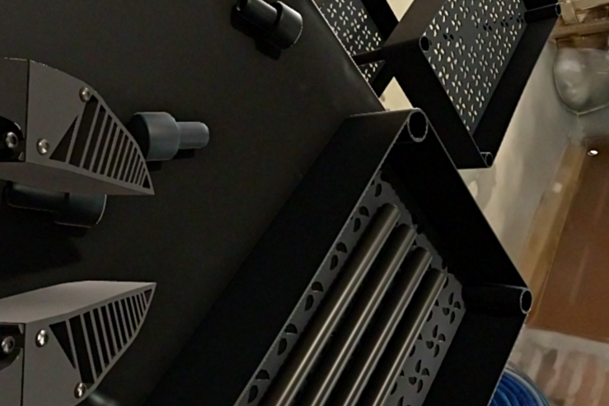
Sideways move to line up with the spot at (477, 322), please.

Roughly 14.5 cm to the right.

Sideways adjustment for the spot at (89, 22)?

Roughly 3.5 cm to the left.

If we only count the gripper's forward direction, how far is the spot at (89, 22) from the fingertips?

4.1 cm more.

Looking at this photo, what's the depth of the spot at (477, 322)?

About 41.4 cm from the camera.

The spot at (477, 322) relative to the end effector axis, up/down, as seen from the wrist camera?

Jog 6.5 cm down.

